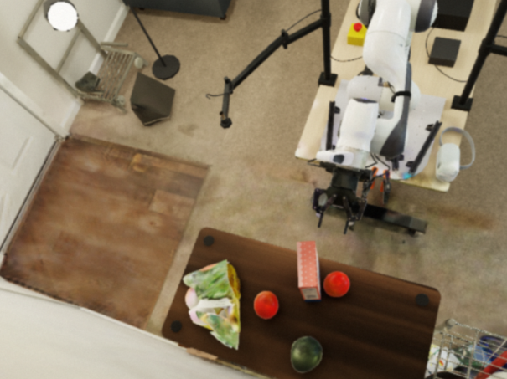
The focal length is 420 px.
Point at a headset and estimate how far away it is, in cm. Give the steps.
Location: (445, 155)
Edges: (437, 153), (475, 156)
Apparent span = sqrt((475 - 437)^2 + (156 - 153)^2) = 38 px
True span: about 15.6 cm
Depth = focal length * true span / apparent span = 420 * 15.6 / 38 = 172.4 cm
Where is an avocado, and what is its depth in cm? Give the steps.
Location: (304, 355)
Edges: (306, 336), (306, 372)
Apparent span = 372 - 336 = 36 px
True span: about 7.3 cm
Depth = focal length * true span / apparent span = 420 * 7.3 / 36 = 85.2 cm
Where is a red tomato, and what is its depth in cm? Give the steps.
Location: (338, 288)
Edges: (323, 284), (349, 284)
Apparent span = 349 - 323 = 26 px
True span: about 5.7 cm
Depth = focal length * true span / apparent span = 420 * 5.7 / 26 = 92.1 cm
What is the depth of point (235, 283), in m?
1.02
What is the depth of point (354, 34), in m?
2.02
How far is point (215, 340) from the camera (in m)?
1.00
